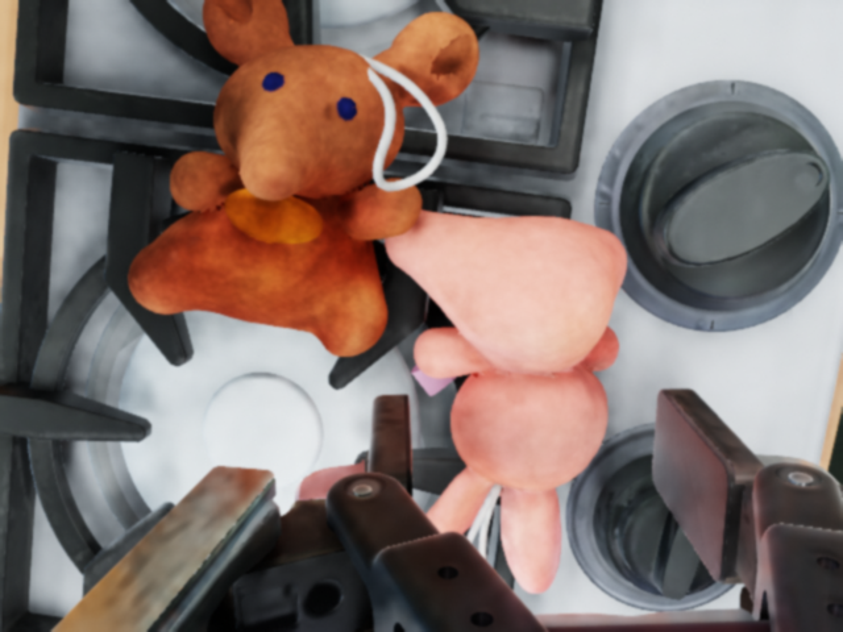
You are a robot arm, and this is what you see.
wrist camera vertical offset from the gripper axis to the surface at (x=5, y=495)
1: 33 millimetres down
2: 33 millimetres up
1: 33 millimetres down
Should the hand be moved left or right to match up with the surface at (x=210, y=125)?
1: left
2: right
1: left
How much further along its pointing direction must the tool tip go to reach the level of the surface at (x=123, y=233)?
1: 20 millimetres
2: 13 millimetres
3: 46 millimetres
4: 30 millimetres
4: 30 millimetres
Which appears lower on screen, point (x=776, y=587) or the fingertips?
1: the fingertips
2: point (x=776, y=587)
2: point (x=776, y=587)
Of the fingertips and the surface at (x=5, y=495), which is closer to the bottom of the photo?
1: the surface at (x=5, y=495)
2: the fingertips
1: the surface at (x=5, y=495)
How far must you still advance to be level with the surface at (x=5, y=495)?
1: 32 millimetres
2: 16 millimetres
1: 32 millimetres
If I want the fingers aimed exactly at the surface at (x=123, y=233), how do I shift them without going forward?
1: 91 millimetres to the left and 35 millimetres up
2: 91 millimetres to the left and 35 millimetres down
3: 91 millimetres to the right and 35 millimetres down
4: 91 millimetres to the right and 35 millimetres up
1: 91 millimetres to the left and 35 millimetres up
